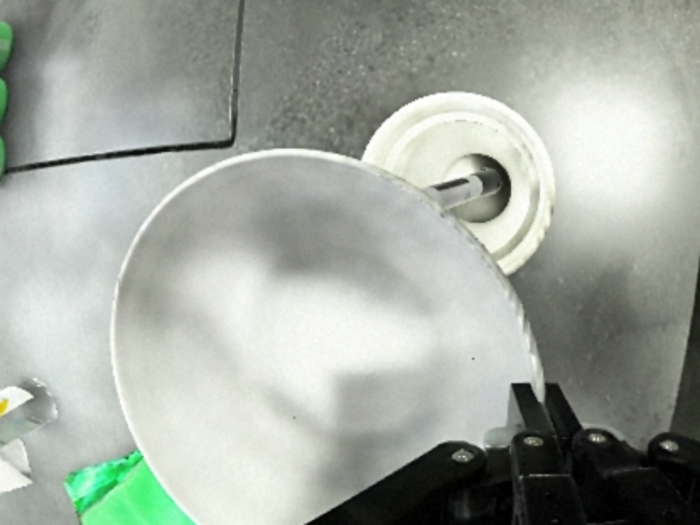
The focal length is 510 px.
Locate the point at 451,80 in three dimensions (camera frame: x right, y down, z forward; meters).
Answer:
(0.071, -0.136, 0.357)

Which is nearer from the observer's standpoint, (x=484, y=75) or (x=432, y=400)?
(x=432, y=400)

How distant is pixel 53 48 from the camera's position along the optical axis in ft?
1.562

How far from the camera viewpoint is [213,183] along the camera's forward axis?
0.575ft

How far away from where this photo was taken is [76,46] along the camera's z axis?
18.27 inches

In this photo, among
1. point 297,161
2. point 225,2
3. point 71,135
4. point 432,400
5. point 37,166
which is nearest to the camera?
point 297,161

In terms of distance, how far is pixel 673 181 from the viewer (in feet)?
1.035

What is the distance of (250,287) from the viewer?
23.4 centimetres

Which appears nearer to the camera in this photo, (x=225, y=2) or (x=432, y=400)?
(x=432, y=400)

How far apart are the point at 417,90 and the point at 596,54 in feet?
0.443

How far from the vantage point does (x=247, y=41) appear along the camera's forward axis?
40.3 centimetres

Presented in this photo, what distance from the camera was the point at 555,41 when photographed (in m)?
0.328

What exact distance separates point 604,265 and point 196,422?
11.53 inches

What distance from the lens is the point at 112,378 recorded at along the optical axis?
51.1 cm

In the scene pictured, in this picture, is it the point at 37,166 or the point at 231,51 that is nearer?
the point at 231,51

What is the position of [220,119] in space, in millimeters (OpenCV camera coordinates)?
(-113, -123, 421)

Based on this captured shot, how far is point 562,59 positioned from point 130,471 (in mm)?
555

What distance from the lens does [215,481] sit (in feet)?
0.715

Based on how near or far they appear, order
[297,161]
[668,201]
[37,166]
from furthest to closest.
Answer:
1. [37,166]
2. [668,201]
3. [297,161]

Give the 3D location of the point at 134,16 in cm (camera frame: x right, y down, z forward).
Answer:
(-21.8, -24.0, 43.6)

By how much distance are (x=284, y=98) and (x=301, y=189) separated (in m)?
0.231

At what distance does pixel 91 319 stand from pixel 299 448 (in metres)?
0.372

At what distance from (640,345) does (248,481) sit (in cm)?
29.6
